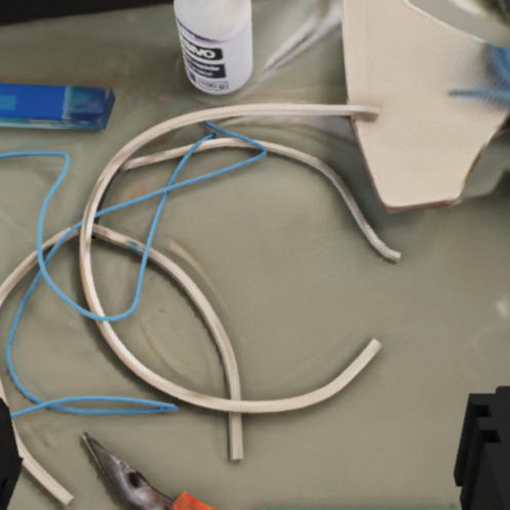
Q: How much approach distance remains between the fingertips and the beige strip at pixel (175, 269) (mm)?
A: 325
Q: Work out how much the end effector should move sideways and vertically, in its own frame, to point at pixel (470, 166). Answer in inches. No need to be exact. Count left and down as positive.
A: (-5, 6)
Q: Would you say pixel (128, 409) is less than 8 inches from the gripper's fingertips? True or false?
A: false
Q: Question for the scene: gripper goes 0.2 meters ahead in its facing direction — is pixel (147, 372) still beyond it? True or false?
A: true
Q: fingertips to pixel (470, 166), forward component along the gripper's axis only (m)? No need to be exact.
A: 0.35
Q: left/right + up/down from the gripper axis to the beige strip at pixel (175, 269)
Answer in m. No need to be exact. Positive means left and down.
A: (0.07, 0.21)
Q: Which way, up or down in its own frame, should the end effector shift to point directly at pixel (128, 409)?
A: down
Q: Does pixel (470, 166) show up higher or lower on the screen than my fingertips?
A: higher
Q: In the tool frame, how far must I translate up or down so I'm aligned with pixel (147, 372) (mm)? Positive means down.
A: 253
